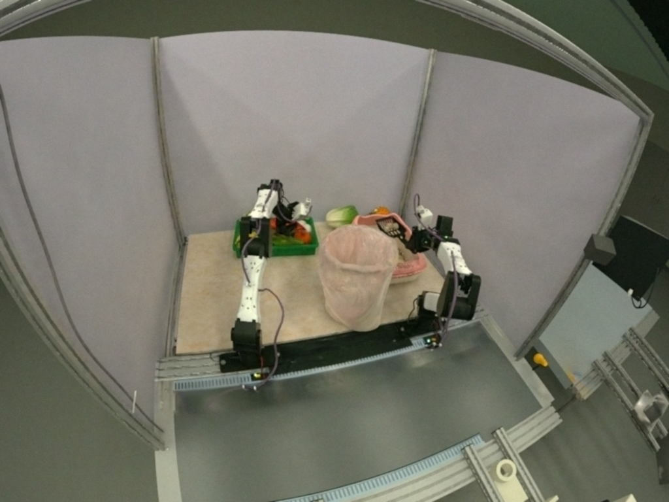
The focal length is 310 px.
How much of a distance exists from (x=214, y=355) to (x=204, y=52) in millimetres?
1133

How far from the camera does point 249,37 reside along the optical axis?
976mm

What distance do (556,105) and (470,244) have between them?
0.685 metres

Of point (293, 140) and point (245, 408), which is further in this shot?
point (293, 140)

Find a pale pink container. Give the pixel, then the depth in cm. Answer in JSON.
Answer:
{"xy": [343, 293], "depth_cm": 86.6}

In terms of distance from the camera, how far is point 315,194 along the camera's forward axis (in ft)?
4.990

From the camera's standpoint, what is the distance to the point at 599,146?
588 mm

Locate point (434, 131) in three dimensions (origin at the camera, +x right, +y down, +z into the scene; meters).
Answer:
(0.479, -0.576, 1.339)

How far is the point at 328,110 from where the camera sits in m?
1.269

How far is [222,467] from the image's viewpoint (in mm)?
605

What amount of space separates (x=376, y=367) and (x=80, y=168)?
0.964 metres

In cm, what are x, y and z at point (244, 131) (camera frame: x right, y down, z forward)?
(-39.0, -51.8, 122.1)

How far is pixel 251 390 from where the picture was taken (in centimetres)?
80.6

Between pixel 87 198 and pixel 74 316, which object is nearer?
pixel 74 316

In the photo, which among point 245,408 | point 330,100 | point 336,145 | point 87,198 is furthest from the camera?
point 336,145

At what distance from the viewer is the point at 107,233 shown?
0.601 meters

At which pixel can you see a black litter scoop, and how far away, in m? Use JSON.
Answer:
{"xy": [403, 230], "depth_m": 1.251}

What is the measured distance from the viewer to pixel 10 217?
0.821 ft

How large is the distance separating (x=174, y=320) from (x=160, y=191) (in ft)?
1.756
